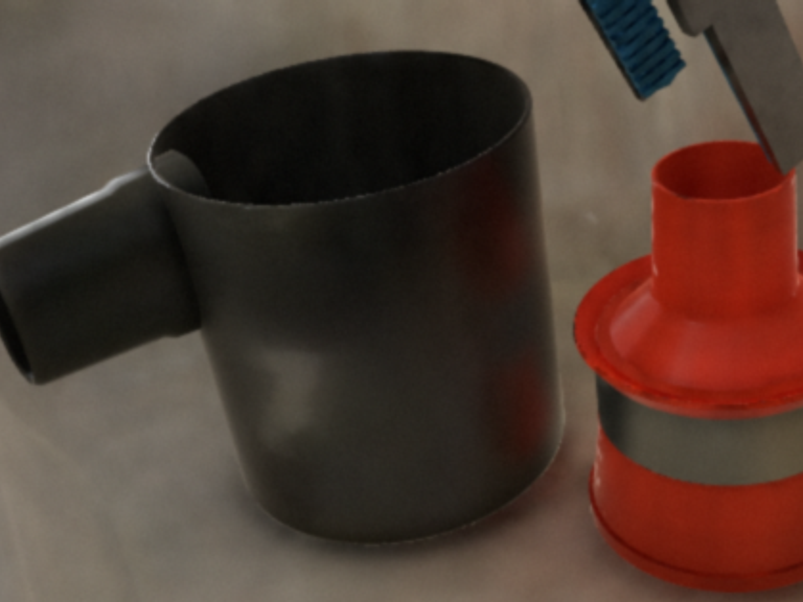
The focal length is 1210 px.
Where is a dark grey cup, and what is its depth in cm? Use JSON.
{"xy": [372, 227], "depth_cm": 37.9}
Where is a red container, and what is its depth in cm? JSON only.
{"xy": [750, 346], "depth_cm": 38.4}
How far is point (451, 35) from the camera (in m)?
0.580
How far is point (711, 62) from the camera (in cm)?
51.1
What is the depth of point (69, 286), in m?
0.392
